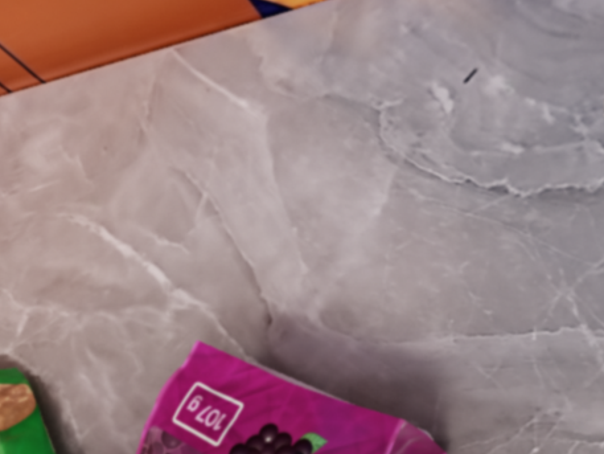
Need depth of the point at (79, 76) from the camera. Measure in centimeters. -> approx. 73.5 cm
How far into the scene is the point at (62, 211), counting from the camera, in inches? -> approx. 26.3 in
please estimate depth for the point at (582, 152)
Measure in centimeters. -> approx. 50.0 cm
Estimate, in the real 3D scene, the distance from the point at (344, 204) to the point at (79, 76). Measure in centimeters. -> approx. 28.0 cm
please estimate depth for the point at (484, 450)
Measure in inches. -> approx. 17.9 in
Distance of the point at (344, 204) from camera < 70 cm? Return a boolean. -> true
